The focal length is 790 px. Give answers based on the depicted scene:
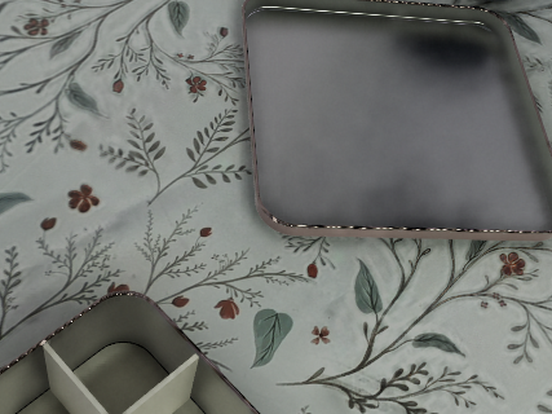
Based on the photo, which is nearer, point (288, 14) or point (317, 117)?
point (317, 117)

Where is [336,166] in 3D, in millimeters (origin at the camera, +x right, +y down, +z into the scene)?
(36, -24, 472)

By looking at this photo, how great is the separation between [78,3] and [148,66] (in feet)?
0.23

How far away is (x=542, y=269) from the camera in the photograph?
0.46 m

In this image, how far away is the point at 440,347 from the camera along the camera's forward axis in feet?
1.37

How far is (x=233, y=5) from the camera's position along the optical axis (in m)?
0.53

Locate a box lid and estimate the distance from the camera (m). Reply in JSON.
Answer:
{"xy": [456, 126], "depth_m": 0.506}

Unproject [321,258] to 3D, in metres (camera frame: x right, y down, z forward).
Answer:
(0.025, 0.028, 0.435)

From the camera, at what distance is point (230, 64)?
504 mm

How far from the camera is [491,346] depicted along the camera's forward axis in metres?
0.42

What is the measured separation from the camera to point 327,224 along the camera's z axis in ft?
1.47

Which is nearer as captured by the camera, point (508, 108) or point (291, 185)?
point (291, 185)

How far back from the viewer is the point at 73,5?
1.668ft

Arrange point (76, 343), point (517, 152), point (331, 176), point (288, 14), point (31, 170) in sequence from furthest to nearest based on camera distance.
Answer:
point (288, 14) → point (517, 152) → point (331, 176) → point (31, 170) → point (76, 343)

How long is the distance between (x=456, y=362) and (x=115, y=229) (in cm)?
19.2

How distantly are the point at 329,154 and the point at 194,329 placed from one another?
0.462 feet

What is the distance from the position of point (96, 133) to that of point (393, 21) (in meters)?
0.23

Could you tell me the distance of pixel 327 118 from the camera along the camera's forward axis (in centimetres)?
49.1
